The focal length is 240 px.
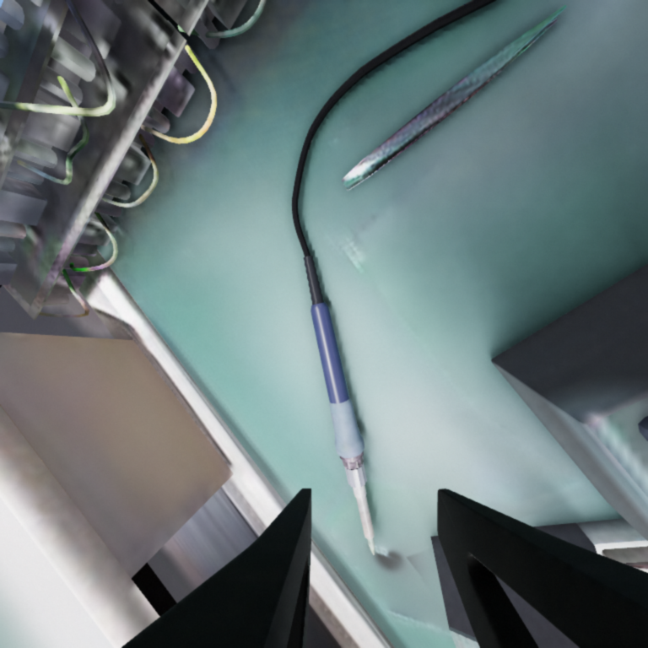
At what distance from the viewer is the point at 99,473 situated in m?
0.171

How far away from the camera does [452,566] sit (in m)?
0.062

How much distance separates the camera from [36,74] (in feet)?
0.450

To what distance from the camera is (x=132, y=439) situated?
19.6cm

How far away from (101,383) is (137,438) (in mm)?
55

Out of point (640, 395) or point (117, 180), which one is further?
point (117, 180)

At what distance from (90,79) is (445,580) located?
420 mm

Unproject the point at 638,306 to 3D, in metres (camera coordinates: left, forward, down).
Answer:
(-0.155, 0.119, -0.009)

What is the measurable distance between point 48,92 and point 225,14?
5.08 inches

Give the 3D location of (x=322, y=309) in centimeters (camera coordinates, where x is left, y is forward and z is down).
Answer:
(0.1, 17.9, -1.1)

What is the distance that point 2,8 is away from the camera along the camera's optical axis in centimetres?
12.3

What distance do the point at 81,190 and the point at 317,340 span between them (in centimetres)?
22.0

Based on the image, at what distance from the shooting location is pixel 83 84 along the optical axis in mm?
174

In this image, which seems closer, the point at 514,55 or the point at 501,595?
the point at 501,595

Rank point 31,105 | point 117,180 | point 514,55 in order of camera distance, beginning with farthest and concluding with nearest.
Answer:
point 117,180 > point 514,55 > point 31,105

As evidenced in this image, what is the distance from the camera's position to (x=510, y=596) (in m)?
0.154

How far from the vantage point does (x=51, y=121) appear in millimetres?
157
